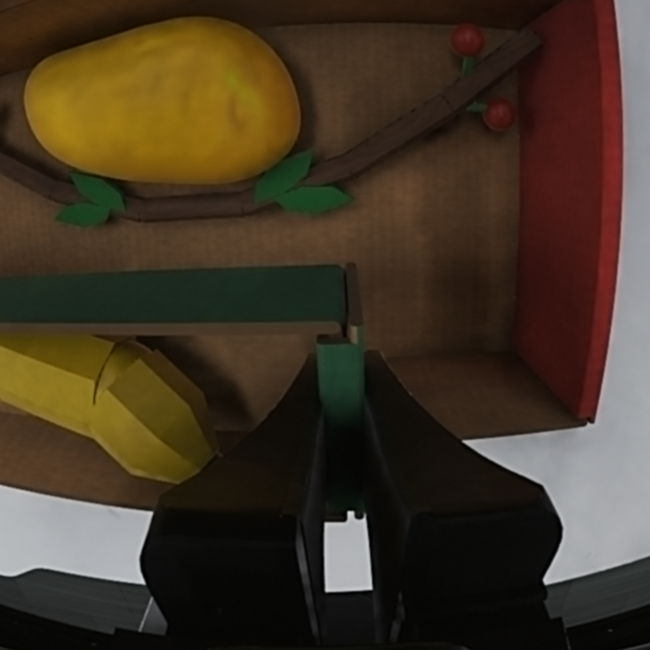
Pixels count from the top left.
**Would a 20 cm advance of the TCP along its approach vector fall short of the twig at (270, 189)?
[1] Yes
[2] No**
2

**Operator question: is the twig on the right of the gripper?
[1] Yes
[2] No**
2

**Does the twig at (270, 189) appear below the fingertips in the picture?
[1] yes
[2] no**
2

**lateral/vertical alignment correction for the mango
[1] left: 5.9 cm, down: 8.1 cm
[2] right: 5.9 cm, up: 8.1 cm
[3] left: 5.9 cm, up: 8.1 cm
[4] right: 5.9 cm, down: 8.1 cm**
3

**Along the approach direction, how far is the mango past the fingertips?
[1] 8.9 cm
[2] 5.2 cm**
2

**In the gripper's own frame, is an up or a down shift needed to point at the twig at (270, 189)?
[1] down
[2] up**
2

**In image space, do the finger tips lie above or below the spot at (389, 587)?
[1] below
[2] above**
2

